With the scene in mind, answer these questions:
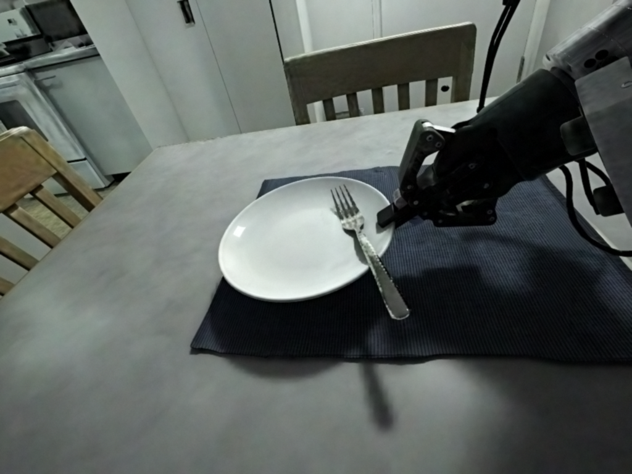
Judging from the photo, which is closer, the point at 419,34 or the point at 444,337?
the point at 444,337

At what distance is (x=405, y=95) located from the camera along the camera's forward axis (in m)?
0.750

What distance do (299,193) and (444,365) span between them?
0.258m

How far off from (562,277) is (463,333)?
121mm

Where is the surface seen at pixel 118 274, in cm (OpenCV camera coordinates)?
(-27.6, 5.2, 43.2)

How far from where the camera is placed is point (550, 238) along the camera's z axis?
34.1 cm

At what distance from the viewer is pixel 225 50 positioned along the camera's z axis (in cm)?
173.3

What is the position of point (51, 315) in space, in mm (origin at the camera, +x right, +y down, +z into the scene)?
(-335, 100, 393)

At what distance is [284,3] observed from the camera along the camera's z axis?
5.150ft

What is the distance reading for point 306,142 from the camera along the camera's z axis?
25.76 inches

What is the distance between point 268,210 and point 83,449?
28.9 cm

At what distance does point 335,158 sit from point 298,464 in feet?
1.541

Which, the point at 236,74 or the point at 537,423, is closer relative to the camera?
the point at 537,423

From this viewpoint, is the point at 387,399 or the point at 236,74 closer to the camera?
the point at 387,399

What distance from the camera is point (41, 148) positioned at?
623mm

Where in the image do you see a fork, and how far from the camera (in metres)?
(384, 279), 0.255 metres

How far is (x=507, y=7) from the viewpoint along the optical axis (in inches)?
11.09

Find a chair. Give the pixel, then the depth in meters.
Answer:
(308, 68), 0.711 meters

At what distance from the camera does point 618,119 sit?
15.2cm
